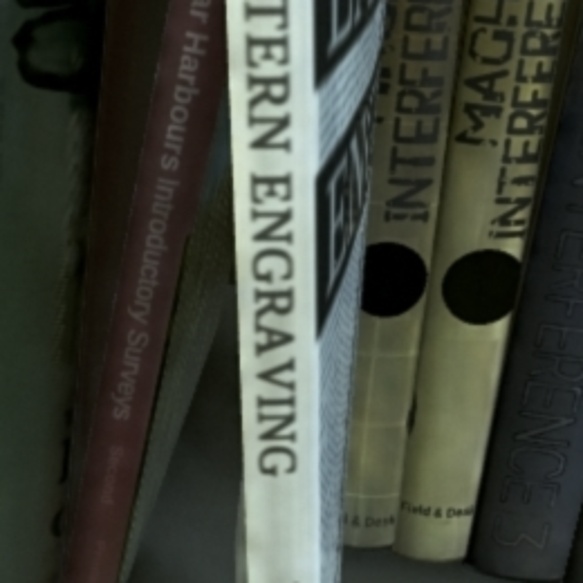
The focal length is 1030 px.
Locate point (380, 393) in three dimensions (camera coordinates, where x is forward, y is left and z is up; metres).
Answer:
(0.330, -0.028, -0.031)

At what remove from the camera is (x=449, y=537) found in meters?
0.36

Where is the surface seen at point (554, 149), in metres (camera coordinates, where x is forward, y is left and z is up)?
(0.298, -0.077, 0.042)

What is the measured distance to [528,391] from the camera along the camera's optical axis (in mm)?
332

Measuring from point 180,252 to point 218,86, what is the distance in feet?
0.14

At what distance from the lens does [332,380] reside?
91 mm

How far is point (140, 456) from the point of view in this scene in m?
0.28

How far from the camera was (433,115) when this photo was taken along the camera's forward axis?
0.954 feet

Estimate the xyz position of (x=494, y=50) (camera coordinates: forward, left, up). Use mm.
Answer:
(283, -57, 68)

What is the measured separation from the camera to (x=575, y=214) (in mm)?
305

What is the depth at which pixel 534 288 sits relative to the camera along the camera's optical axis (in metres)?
0.32

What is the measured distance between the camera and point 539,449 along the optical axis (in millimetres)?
341

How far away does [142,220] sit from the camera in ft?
0.82
